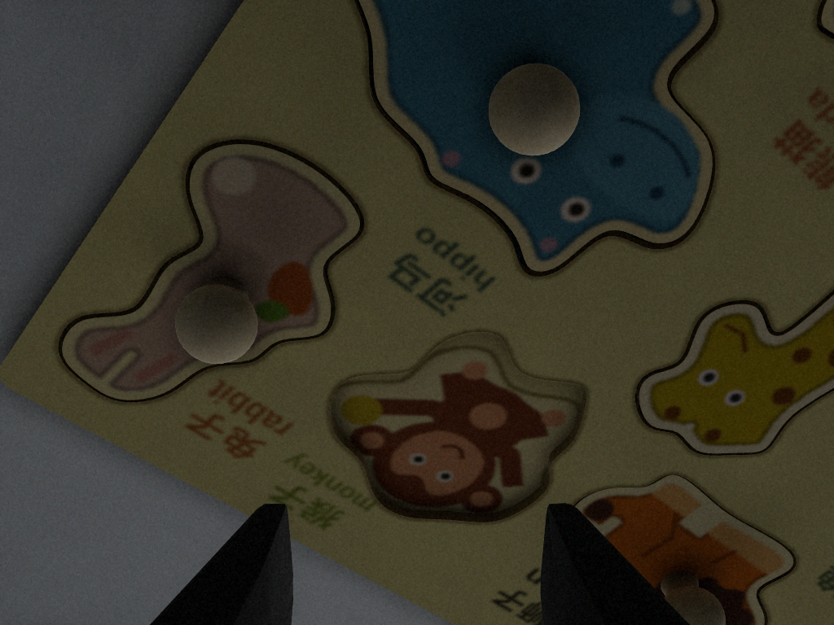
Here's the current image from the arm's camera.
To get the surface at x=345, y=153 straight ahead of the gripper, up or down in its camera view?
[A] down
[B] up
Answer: B
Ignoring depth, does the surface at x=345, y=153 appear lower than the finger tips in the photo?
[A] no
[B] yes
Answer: A
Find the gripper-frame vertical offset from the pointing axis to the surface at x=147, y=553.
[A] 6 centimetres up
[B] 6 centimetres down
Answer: B
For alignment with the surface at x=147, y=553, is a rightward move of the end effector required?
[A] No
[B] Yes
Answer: A
